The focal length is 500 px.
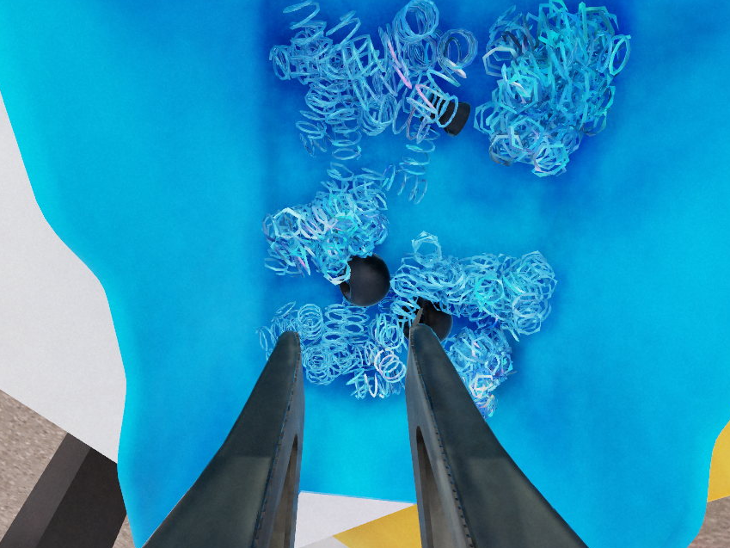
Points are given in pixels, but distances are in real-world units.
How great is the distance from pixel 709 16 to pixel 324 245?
0.280ft

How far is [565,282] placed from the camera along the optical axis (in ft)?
0.432

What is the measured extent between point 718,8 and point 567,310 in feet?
0.235

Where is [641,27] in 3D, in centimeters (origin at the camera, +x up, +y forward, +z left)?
(5.0, 10.2, -5.6)

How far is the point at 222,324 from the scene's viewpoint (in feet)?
0.394

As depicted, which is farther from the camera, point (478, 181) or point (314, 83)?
point (478, 181)

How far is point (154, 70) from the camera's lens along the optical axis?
73 mm

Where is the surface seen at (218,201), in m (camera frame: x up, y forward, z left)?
(0.015, 0.104, 0.031)

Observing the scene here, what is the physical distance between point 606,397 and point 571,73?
0.073 meters

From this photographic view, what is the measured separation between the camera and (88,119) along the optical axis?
0.063 metres

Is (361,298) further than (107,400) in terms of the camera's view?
No

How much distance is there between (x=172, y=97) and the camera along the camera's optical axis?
3.13 inches

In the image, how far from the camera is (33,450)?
1011mm

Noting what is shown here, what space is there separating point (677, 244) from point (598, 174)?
0.089 ft

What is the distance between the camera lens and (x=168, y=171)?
83mm

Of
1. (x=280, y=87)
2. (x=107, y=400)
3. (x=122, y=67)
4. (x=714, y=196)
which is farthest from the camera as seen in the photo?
(x=107, y=400)

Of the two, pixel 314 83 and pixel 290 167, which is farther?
pixel 290 167

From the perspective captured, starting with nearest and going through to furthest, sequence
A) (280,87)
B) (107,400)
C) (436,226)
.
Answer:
(280,87) → (436,226) → (107,400)

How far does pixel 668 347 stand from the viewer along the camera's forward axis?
10.1 centimetres

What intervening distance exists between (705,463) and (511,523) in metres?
0.058

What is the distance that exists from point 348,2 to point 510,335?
10.6cm

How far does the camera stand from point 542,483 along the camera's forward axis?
140 mm

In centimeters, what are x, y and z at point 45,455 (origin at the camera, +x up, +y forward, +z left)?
(-37.9, 101.9, 67.0)
